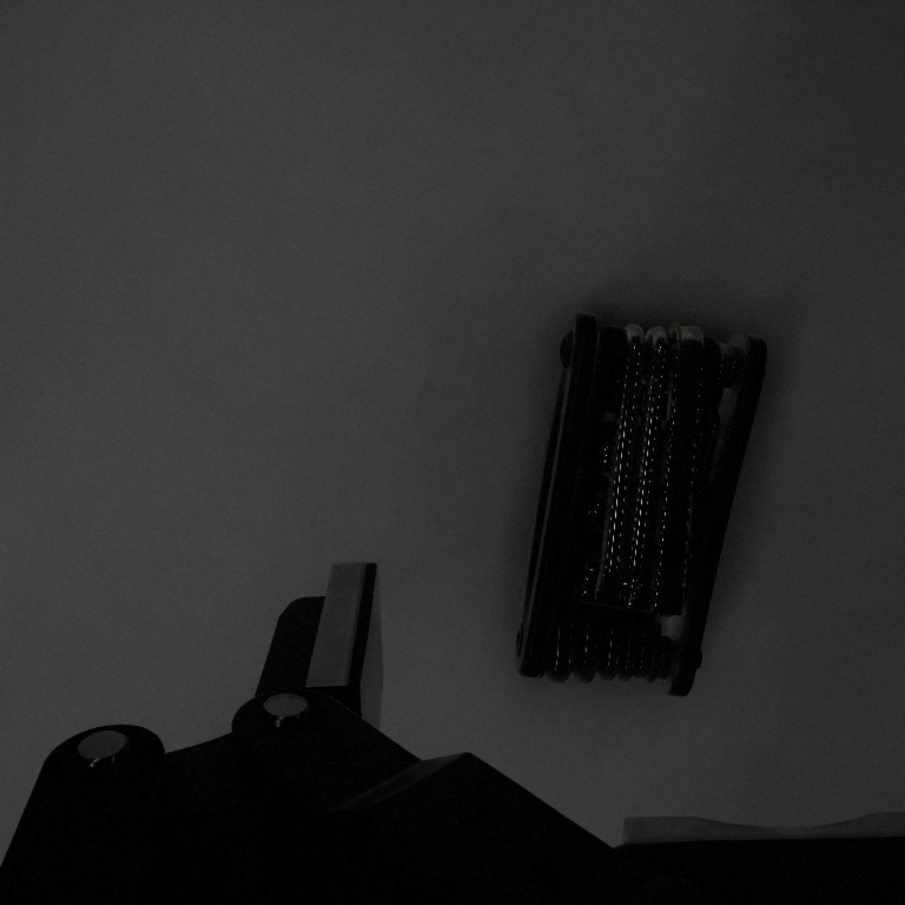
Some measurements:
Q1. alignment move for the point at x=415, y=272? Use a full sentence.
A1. Lining the jaws up with the point at x=415, y=272 requires a translation of 1.5 inches left and 1.6 inches up.

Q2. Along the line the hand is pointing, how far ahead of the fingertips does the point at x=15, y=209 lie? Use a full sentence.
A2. The fingertips would come level with the point at x=15, y=209 after a forward move of 3.4 inches.

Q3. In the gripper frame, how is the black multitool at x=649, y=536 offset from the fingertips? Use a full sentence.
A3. The hand-frame displacement from the fingertips to the black multitool at x=649, y=536 is 0.6 inches right, 0.6 inches down and 2.1 inches forward.

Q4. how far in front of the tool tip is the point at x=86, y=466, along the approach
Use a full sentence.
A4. Along where the gripper points, the separation between its tips and the point at x=86, y=466 is 3.4 inches.

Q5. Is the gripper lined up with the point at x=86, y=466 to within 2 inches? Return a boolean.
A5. False

